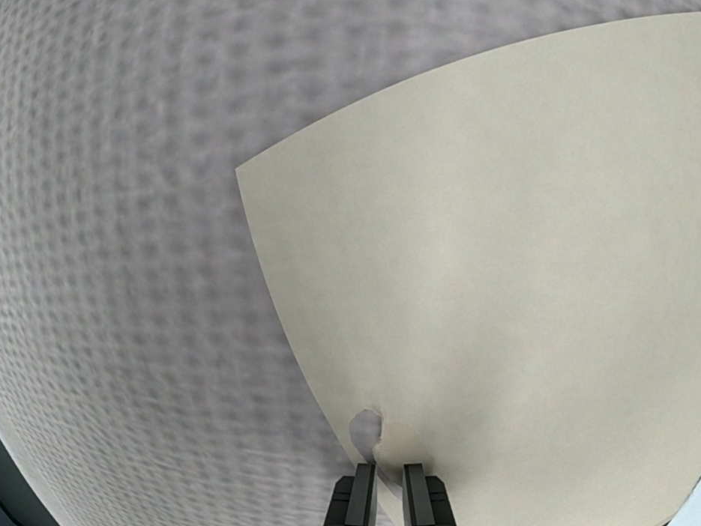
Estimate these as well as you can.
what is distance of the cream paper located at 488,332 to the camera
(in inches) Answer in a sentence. The cream paper located at 488,332 has a depth from the camera of 3.7 inches.
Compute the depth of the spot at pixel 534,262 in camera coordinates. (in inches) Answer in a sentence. The distance between the camera and the spot at pixel 534,262 comes out to 3.5 inches.
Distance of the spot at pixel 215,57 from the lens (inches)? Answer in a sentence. The camera sees the spot at pixel 215,57 at a depth of 3.4 inches.
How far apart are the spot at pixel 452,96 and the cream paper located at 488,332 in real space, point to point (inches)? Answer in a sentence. The vector from the spot at pixel 452,96 to the cream paper located at 488,332 has a length of 2.6 inches.
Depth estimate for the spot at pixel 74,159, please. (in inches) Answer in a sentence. Judging by eye, the spot at pixel 74,159 is 3.9 inches from the camera.
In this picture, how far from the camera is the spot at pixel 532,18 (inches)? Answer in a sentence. The range from the camera to the spot at pixel 532,18 is 2.8 inches.
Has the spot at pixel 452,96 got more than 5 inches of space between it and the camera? no
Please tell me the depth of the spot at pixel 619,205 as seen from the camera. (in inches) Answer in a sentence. The camera depth at the spot at pixel 619,205 is 3.2 inches.
